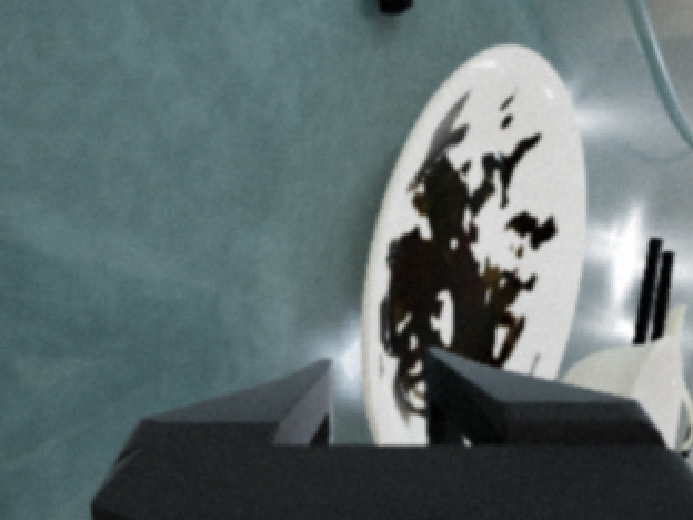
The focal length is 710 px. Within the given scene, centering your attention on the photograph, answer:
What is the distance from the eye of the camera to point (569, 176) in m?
0.259

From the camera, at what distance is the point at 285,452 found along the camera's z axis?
0.084 metres

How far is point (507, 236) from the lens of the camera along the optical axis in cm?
25.7

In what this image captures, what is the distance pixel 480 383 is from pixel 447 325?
0.129 m

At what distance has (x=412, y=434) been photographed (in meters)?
0.208

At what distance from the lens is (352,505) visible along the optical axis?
78mm

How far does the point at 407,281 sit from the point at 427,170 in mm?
33

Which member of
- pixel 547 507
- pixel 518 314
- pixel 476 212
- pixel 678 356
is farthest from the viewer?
pixel 678 356

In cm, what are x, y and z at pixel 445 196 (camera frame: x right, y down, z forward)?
(3.1, -1.9, 21.9)

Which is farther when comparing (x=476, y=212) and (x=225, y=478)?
(x=476, y=212)

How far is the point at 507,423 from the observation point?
84 mm

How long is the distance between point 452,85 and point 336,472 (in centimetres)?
12.3

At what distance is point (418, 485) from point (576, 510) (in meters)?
0.017

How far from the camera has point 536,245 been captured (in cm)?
26.6

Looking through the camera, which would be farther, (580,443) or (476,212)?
(476,212)

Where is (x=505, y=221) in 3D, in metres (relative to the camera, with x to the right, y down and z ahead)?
(0.057, -0.014, 0.254)

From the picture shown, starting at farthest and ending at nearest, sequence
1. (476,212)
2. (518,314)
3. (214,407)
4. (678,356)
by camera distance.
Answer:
(678,356) → (518,314) → (476,212) → (214,407)

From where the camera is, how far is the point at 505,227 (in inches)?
10.03

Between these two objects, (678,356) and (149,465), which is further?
(678,356)

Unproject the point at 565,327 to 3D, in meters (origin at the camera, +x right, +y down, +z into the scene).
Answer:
(0.086, 0.027, 0.274)

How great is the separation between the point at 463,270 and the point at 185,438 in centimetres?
16.1

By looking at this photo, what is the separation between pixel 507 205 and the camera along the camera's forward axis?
0.829ft
